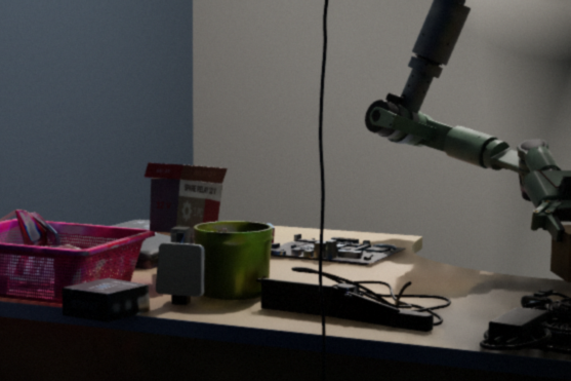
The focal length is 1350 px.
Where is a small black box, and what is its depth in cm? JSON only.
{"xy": [111, 301], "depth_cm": 195.8}
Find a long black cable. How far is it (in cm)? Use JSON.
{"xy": [334, 278], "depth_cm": 207.3}
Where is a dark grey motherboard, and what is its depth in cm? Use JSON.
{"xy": [337, 255], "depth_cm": 244.0}
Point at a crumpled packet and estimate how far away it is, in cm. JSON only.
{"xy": [40, 235], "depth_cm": 228.4}
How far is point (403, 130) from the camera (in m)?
2.62
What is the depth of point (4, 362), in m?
2.23
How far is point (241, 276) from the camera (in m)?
2.09
